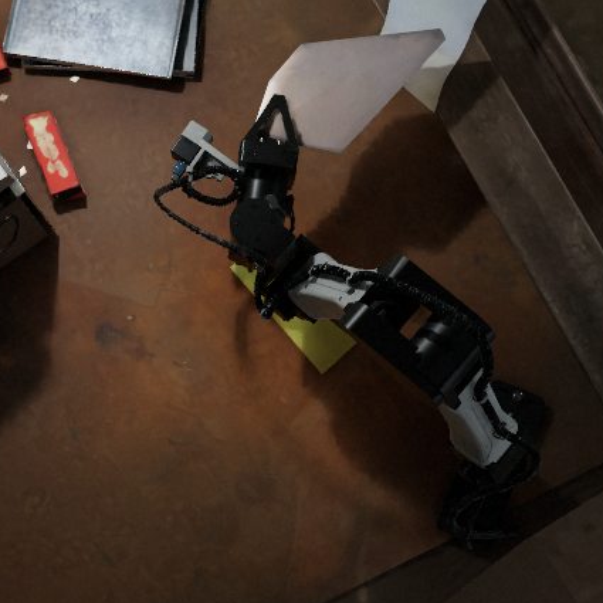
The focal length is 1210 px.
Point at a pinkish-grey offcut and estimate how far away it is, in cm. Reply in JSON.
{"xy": [336, 85], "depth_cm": 143.5}
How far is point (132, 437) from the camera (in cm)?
153.9
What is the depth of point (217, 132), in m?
1.614
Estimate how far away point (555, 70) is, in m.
1.590
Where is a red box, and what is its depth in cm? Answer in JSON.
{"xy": [41, 122], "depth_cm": 159.7}
